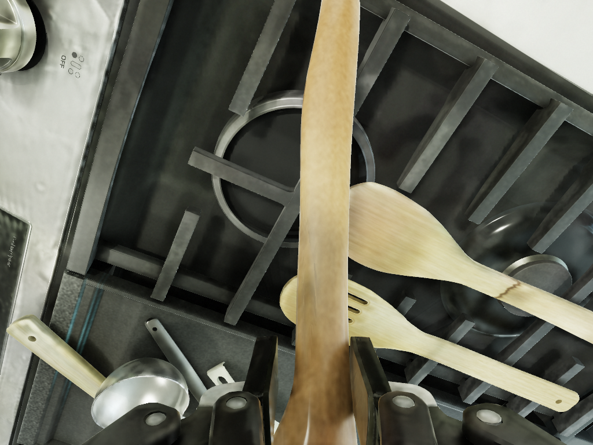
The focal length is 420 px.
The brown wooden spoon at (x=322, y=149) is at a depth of 16 cm.
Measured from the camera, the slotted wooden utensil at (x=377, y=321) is 33 cm away.
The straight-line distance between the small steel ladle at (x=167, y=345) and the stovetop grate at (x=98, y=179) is 15 cm.
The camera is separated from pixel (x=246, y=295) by 32 cm.
